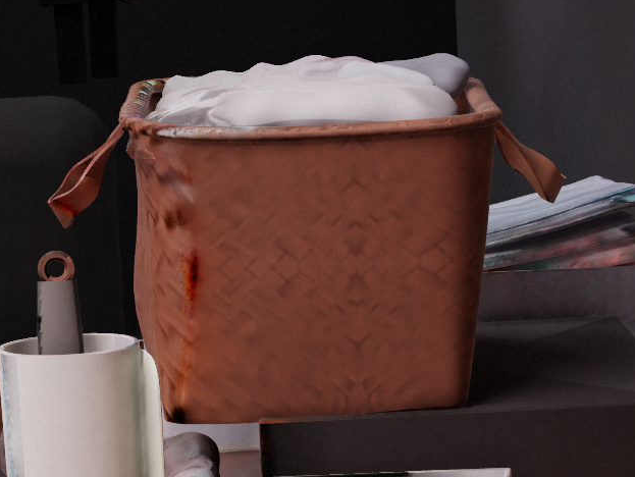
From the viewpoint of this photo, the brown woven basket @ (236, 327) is 1.79 m away.
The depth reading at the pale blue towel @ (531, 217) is 2.16 m.
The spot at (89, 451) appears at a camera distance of 1.51 m.
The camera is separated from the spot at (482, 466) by 1.80 m.
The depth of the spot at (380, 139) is 1.76 m.
